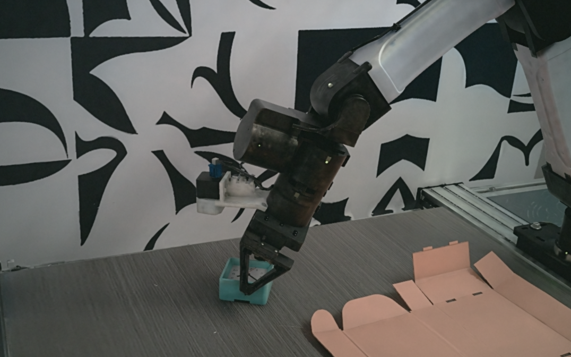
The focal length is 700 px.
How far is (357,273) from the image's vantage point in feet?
3.145

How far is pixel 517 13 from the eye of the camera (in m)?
0.806

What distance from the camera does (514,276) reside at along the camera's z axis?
941 millimetres

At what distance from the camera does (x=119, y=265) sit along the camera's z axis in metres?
0.939

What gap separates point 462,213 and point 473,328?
34.3 centimetres

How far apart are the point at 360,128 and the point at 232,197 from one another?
0.185m

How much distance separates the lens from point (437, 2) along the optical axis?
77.8 cm

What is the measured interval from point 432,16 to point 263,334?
405 millimetres

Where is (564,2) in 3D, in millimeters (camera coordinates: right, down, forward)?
(305, -193, 778)

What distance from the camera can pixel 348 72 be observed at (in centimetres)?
77.7

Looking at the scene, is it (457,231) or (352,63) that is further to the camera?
(457,231)

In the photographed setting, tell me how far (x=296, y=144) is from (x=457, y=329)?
0.299 metres

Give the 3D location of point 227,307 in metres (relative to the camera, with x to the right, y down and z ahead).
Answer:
(-0.072, 0.159, 0.861)

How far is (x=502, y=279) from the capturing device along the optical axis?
942mm

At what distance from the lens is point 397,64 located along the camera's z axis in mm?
774

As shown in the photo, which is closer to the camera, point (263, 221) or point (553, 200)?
point (263, 221)

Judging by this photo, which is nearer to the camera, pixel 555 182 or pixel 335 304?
pixel 335 304

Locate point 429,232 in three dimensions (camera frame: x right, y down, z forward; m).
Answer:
(0.223, 0.084, 1.090)

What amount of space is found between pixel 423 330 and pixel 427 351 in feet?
0.135

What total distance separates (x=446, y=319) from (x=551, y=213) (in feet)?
1.378

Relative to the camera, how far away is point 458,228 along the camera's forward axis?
1.110 metres

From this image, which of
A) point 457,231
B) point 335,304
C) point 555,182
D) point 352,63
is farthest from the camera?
point 457,231

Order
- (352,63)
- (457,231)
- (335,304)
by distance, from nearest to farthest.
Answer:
(352,63)
(335,304)
(457,231)
